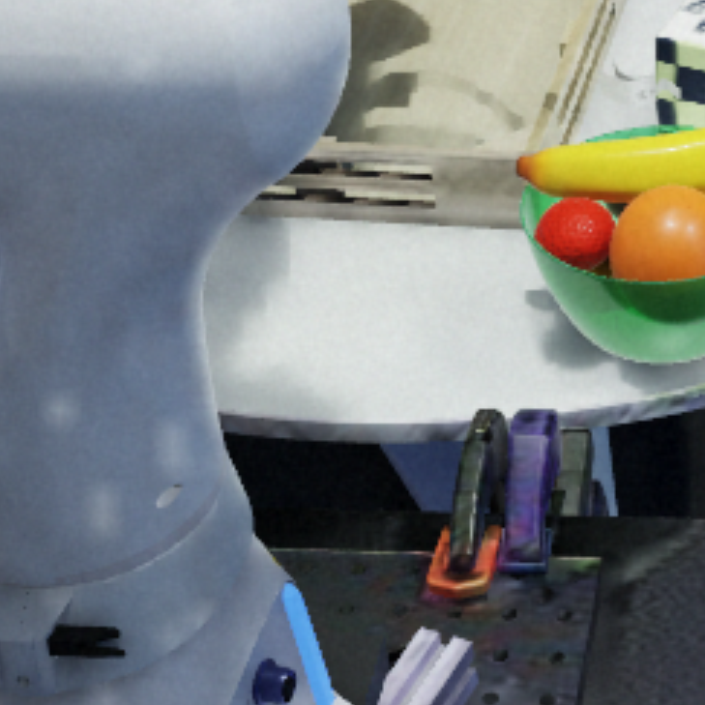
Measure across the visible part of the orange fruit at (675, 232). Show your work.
Physical span ≈ 5.3 cm
Endpoints: (675, 185), (675, 281)
Span in the image = 281 - 185 = 96 px
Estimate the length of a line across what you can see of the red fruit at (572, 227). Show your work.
Physical span ≈ 4.1 cm
Endpoints: (545, 209), (608, 251)
Span in the image = √((608 - 545)² + (251 - 209)²) = 76 px
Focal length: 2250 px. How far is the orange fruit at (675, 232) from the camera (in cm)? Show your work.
Distance from the camera = focal length · physical span / span in the image = 2250 · 5.3 / 96 = 124.2 cm
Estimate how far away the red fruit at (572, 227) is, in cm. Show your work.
Distance from the camera = focal length · physical span / span in the image = 2250 · 4.1 / 76 = 121.4 cm
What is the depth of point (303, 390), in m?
1.239
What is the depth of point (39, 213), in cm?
70.7
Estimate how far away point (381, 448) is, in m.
2.332
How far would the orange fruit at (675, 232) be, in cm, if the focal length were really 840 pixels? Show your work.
Distance from the camera = focal length · physical span / span in the image = 840 · 5.3 / 96 = 46.4 cm
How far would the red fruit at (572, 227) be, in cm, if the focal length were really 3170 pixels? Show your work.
Distance from the camera = focal length · physical span / span in the image = 3170 · 4.1 / 76 = 171.0 cm
